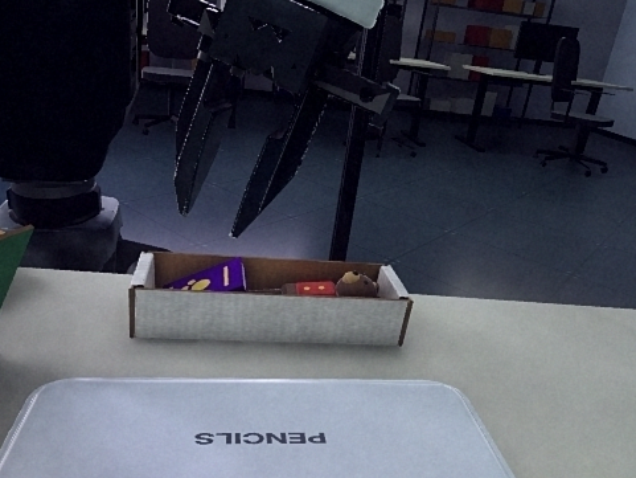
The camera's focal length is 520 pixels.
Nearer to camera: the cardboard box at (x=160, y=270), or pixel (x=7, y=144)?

cardboard box at (x=160, y=270)

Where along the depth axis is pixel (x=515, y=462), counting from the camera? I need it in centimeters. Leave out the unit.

27.9

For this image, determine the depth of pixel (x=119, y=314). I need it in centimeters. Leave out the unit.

34.7

